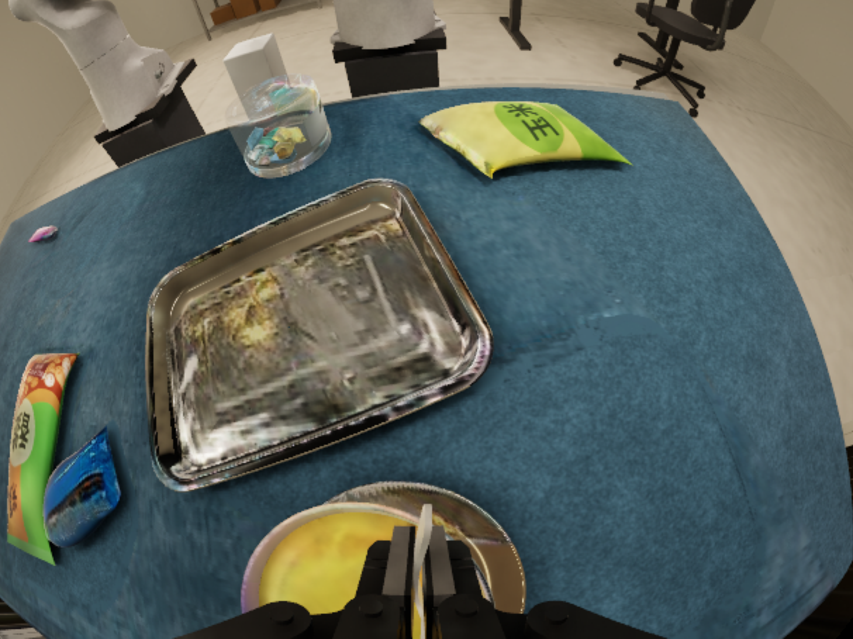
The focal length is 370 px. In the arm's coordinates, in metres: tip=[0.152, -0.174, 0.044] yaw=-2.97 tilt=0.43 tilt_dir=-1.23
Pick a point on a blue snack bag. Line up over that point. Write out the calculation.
Blue snack bag: at (87, 486)
Spot straight below the gripper: (428, 534)
Offset right in the picture ~ -0.267 m
Offset up in the picture ~ -0.018 m (as if seen from straight overhead; perspective puts the point's pixel above the landing spot)
Picture right, in the arm's axes = (cos(yaw), sin(yaw)) = (cos(-2.97), sin(-2.97)) = (-0.985, -0.171)
Picture up, in the arm's axes = (-sin(yaw), cos(yaw)) = (0.171, -0.985)
Move = offset right * picture right + offset up * picture up = -0.267 * (-0.985, -0.171) + (-0.018) * (0.171, -0.985) = (0.260, 0.063) m
Goal = tip + move = (0.152, -0.174) + (0.260, 0.063) = (0.412, -0.111) m
Length of the move = sqrt(0.260**2 + 0.063**2) = 0.268 m
Lined up already (within 0.02 m)? 0.268 >= 0.02, so no
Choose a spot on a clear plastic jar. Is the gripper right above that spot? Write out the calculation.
Clear plastic jar: at (273, 107)
Spot straight below the gripper: (428, 534)
Offset right in the picture ~ -0.142 m
Offset up in the picture ~ 0.328 m
Picture right, in the arm's axes = (cos(yaw), sin(yaw)) = (cos(-2.97), sin(-2.97)) = (-0.985, -0.171)
Picture up, in the arm's axes = (-sin(yaw), cos(yaw)) = (0.171, -0.985)
Move = offset right * picture right + offset up * picture up = -0.142 * (-0.985, -0.171) + 0.328 * (0.171, -0.985) = (0.196, -0.299) m
Goal = tip + move = (0.152, -0.174) + (0.196, -0.299) = (0.348, -0.473) m
Length of the move = sqrt(0.196**2 + (-0.299)**2) = 0.358 m
Lined up (within 0.02 m)? 0.358 >= 0.02, so no
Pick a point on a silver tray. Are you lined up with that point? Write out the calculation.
Silver tray: at (223, 317)
Spot straight below the gripper: (428, 534)
Offset right in the picture ~ -0.168 m
Offset up in the picture ~ 0.142 m
Picture right, in the arm's axes = (cos(yaw), sin(yaw)) = (cos(-2.97), sin(-2.97)) = (-0.985, -0.171)
Picture up, in the arm's axes = (-sin(yaw), cos(yaw)) = (0.171, -0.985)
Move = offset right * picture right + offset up * picture up = -0.168 * (-0.985, -0.171) + 0.142 * (0.171, -0.985) = (0.190, -0.111) m
Goal = tip + move = (0.152, -0.174) + (0.190, -0.111) = (0.342, -0.285) m
Length of the move = sqrt(0.190**2 + (-0.111)**2) = 0.220 m
Lined up (within 0.02 m)? 0.220 >= 0.02, so no
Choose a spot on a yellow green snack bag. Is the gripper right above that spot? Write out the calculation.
Yellow green snack bag: at (548, 134)
Spot straight below the gripper: (428, 534)
Offset right in the picture ~ 0.113 m
Offset up in the picture ~ 0.306 m
Picture right, in the arm's axes = (cos(yaw), sin(yaw)) = (cos(-2.97), sin(-2.97)) = (-0.985, -0.171)
Picture up, in the arm's axes = (-sin(yaw), cos(yaw)) = (0.171, -0.985)
Move = offset right * picture right + offset up * picture up = 0.113 * (-0.985, -0.171) + 0.306 * (0.171, -0.985) = (-0.059, -0.321) m
Goal = tip + move = (0.152, -0.174) + (-0.059, -0.321) = (0.093, -0.495) m
Length of the move = sqrt((-0.059)**2 + (-0.321)**2) = 0.326 m
Lined up (within 0.02 m)? 0.326 >= 0.02, so no
